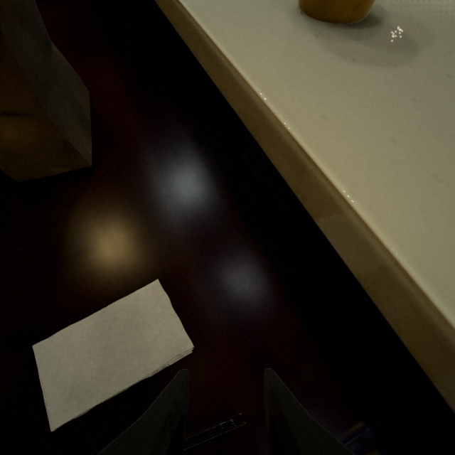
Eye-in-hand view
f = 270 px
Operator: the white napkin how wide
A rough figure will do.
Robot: Roughly 9 centimeters.
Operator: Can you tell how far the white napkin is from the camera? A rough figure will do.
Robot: That's 29 centimeters.
